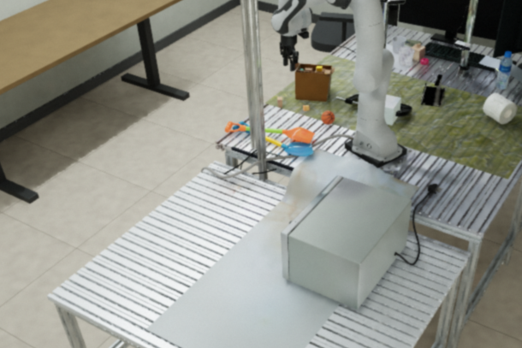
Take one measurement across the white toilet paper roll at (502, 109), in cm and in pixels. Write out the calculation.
Physical size ≈ 14.6 cm
Edge pixels: (486, 99), (513, 117)
Size in pixels = √((513 − 486)² + (117 − 99)²) = 32 px
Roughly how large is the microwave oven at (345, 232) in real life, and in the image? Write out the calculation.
Physical size ≈ 44.9 cm
Edge pixels: (320, 293), (366, 184)
Size in pixels = √((366 − 320)² + (293 − 184)²) = 118 px
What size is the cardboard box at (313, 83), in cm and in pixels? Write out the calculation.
Physical size ≈ 17.5 cm
Edge pixels: (312, 100), (315, 64)
Size in pixels = √((315 − 312)² + (100 − 64)²) = 36 px
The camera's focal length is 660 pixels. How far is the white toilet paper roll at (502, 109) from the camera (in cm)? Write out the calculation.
Depth = focal length × physical size ÷ size in pixels = 660 × 14.6 ÷ 32 = 301.1 cm
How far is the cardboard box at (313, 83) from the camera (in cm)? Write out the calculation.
Depth = focal length × physical size ÷ size in pixels = 660 × 17.5 ÷ 36 = 320.8 cm
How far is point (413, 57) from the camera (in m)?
3.462
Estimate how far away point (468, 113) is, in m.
3.063
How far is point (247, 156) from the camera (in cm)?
286.1
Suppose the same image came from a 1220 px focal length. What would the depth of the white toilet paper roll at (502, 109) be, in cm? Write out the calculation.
Depth = focal length × physical size ÷ size in pixels = 1220 × 14.6 ÷ 32 = 556.6 cm
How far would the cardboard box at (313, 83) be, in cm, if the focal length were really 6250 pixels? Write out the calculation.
Depth = focal length × physical size ÷ size in pixels = 6250 × 17.5 ÷ 36 = 3038.2 cm
